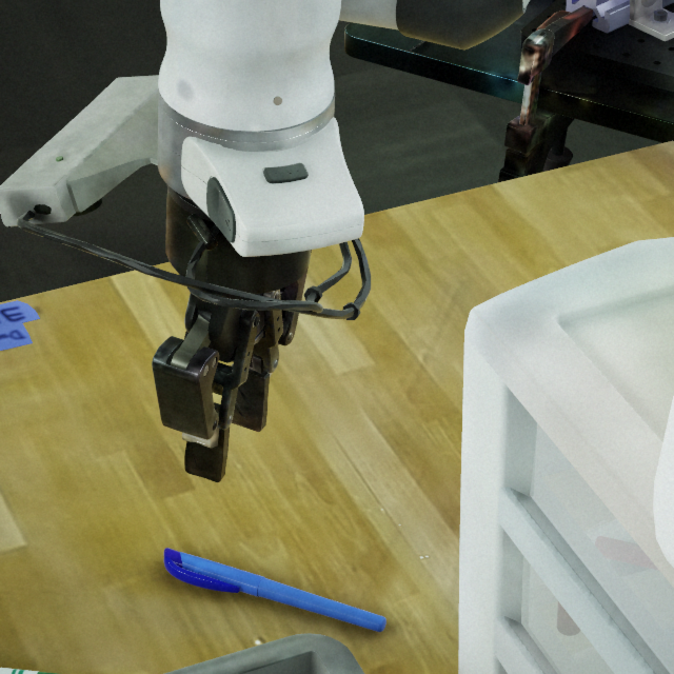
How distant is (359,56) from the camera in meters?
1.92

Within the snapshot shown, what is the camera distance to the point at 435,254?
5.484ft

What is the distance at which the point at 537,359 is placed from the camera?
41.36 inches

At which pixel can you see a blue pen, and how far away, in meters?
(273,593), 1.380 meters

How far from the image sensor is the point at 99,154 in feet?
4.09

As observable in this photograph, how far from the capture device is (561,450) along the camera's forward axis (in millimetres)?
1023

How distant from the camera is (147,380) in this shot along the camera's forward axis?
1558mm

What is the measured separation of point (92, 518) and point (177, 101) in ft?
1.10

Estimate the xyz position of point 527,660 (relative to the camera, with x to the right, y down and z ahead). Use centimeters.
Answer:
(8.5, 14.5, 111.9)

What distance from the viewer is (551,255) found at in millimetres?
1669

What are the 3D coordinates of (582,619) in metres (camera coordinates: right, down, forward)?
(0.103, 0.119, 1.046)

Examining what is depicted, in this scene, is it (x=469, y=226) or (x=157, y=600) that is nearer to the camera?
(x=157, y=600)

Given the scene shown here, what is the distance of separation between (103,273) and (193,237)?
1.78 m

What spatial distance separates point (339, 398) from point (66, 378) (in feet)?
0.57

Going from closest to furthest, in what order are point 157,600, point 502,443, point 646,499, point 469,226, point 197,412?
1. point 646,499
2. point 502,443
3. point 197,412
4. point 157,600
5. point 469,226

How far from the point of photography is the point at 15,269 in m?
3.03

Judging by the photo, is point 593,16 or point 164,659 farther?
point 593,16

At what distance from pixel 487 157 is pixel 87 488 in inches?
71.70
